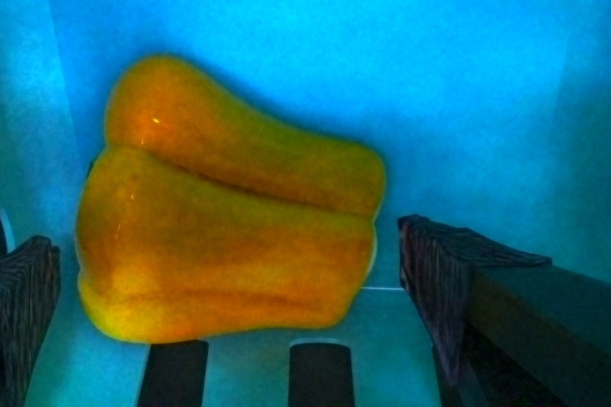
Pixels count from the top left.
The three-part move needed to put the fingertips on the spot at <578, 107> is 7 centimetres right, 2 centimetres up and 1 centimetre forward.
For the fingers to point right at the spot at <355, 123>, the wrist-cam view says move up.
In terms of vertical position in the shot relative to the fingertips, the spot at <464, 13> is further up.
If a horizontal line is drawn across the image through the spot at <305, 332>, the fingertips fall above it.
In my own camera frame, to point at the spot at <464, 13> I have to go up.
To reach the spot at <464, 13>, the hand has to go right.
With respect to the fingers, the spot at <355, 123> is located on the right.
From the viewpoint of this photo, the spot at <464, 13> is 14 centimetres away.
